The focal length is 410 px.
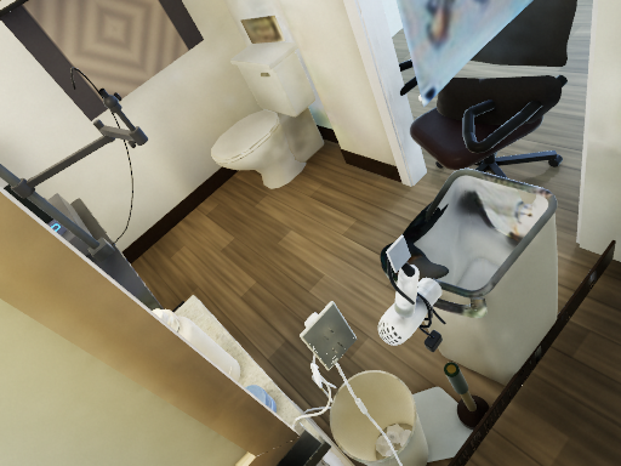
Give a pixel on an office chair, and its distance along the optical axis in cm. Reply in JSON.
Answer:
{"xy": [473, 112], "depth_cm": 162.8}

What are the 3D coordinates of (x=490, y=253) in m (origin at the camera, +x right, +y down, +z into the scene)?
(0.629, 0.070, 1.442)

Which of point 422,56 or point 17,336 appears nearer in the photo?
point 17,336

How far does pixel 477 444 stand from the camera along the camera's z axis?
1.36 m

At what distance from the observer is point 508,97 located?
1.58 meters

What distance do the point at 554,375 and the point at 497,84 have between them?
109.0 cm

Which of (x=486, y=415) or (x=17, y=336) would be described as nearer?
(x=17, y=336)

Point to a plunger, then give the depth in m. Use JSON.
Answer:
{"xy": [467, 405], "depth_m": 1.359}

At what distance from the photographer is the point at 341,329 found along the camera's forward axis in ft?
2.12

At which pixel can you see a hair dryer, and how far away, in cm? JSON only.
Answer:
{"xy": [393, 324], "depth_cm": 78.7}

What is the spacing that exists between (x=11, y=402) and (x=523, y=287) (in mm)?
1168

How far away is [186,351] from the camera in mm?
468

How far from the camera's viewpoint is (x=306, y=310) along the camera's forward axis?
204.3cm

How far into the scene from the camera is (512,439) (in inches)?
53.41

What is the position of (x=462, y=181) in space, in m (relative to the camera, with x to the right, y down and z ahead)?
(0.473, -0.160, 1.285)

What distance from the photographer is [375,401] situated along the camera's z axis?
141.8 cm

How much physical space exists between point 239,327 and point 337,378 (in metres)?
0.64

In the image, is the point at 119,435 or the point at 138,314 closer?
the point at 138,314

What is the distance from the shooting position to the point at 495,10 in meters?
0.61

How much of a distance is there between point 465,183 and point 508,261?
323 millimetres
